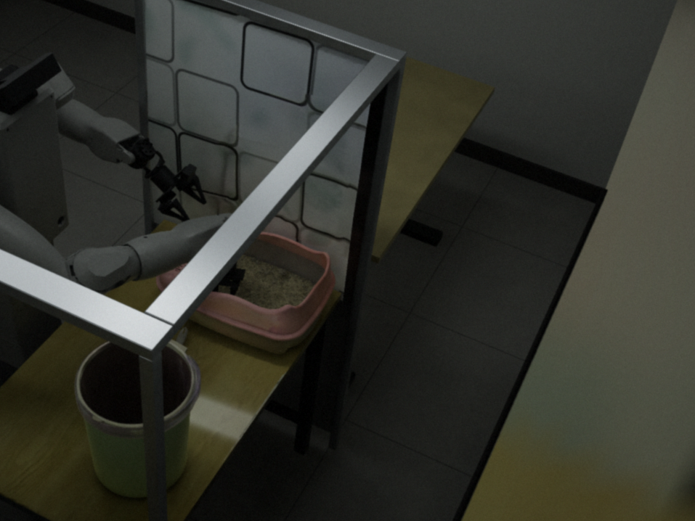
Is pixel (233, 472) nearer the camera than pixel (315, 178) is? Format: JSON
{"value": false}

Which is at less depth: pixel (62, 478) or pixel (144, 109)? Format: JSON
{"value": "pixel (62, 478)"}

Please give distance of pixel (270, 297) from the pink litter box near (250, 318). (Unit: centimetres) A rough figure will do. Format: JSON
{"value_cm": 21}

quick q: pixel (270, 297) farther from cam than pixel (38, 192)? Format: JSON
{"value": true}

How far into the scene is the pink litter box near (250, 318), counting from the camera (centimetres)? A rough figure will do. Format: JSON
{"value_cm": 257}

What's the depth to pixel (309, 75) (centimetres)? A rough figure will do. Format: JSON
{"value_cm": 241}

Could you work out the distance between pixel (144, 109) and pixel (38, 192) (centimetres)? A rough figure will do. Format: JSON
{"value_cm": 50}

